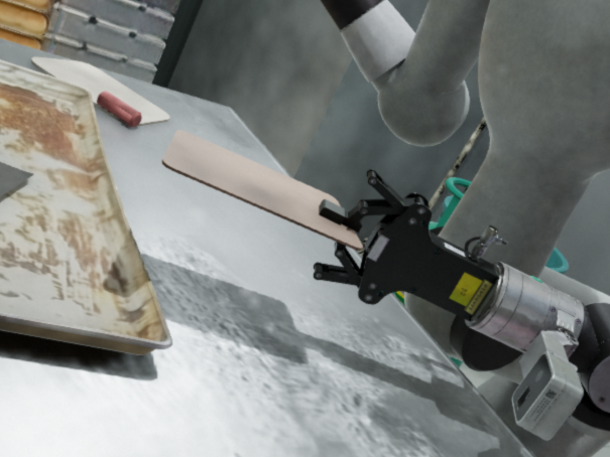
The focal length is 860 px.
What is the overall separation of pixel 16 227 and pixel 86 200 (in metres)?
0.100

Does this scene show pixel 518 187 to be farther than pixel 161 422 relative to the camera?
Yes

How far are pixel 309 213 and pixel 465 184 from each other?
59.88 inches

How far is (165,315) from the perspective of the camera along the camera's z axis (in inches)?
24.28

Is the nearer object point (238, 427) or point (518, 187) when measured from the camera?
point (238, 427)

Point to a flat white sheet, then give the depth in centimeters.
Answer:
[105, 96], 93.5 centimeters

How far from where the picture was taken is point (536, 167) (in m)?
0.851

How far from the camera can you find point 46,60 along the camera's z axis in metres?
0.995

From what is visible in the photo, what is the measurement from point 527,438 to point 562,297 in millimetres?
496

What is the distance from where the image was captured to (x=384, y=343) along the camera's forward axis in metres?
0.734

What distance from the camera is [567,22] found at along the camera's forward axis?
77.4 centimetres

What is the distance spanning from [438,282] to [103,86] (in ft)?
1.743

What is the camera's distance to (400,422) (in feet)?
2.059

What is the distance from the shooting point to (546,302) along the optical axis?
2.116 feet

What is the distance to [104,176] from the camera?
74.9 cm

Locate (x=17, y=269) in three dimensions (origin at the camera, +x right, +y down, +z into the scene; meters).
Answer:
(-0.190, 0.027, 0.575)

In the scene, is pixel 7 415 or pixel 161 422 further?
pixel 161 422

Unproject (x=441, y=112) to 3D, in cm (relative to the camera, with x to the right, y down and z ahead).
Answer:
(18.6, -15.9, 116.9)
